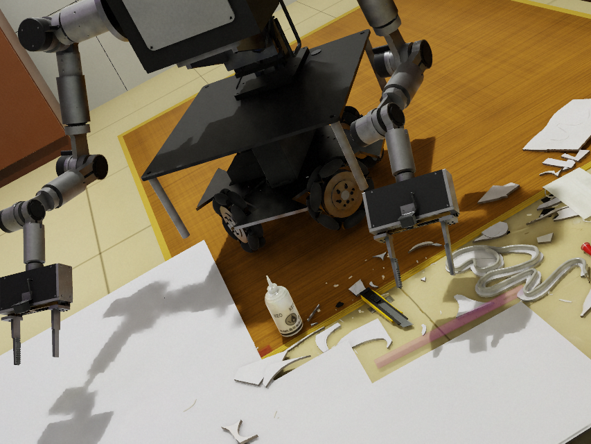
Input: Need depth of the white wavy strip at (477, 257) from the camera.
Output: 1.67 m
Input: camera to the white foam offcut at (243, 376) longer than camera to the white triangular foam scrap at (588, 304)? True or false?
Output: True
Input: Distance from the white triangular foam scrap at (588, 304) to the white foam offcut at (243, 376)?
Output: 0.67 m
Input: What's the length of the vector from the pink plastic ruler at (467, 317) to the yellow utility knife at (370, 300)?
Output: 0.23 m
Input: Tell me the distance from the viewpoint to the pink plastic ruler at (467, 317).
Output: 1.53 m
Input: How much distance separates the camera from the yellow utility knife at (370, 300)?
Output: 1.69 m
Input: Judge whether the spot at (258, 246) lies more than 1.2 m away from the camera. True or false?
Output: True
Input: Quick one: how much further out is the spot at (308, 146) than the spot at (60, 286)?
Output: 0.44 m
